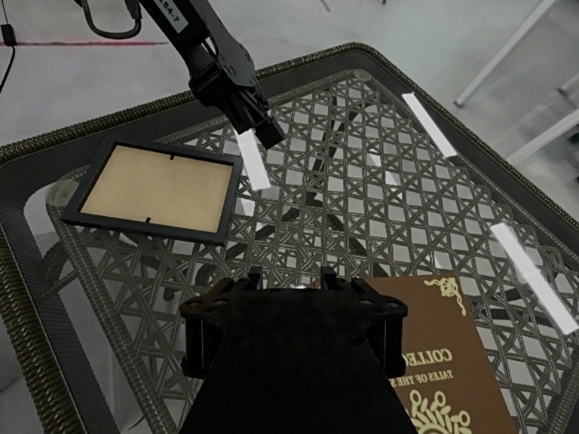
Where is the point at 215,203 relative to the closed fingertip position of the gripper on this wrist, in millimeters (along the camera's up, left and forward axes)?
(58, 84, 110)

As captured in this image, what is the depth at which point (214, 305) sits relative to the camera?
0.098m

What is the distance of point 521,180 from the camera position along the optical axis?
404 millimetres

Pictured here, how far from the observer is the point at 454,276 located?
0.247 metres

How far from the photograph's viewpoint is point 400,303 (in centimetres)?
10.0

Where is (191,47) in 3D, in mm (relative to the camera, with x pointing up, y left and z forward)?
(119, 68, 173)

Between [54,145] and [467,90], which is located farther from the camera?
[467,90]

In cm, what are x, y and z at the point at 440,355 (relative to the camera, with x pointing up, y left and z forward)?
(-11.7, -12.8, 21.0)

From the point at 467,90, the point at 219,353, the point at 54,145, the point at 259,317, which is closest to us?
the point at 219,353

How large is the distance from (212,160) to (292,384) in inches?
11.05

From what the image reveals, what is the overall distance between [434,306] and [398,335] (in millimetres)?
164

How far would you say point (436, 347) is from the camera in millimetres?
212

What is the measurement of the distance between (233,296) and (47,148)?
32.5 cm

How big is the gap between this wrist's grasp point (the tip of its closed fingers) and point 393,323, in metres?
0.080

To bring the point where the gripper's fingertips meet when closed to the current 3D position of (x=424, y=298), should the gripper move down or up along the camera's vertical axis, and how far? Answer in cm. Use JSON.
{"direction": "down", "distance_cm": 3.3}

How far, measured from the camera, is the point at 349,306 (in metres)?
0.097

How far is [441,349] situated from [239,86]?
0.855 ft

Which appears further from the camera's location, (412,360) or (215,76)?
(412,360)

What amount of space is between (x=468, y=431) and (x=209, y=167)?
0.338 m

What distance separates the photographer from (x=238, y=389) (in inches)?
2.14

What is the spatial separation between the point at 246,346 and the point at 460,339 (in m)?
0.232

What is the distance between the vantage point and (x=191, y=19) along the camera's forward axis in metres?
0.148

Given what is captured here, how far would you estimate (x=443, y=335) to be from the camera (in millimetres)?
218

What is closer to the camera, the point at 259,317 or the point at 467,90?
the point at 259,317

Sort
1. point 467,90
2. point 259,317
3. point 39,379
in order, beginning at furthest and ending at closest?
point 467,90 → point 39,379 → point 259,317

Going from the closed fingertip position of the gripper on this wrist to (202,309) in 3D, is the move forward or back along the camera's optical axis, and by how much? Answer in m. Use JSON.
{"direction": "back", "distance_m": 0.073}

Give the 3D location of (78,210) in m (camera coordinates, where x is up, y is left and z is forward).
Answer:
(0.006, 0.208, 0.244)
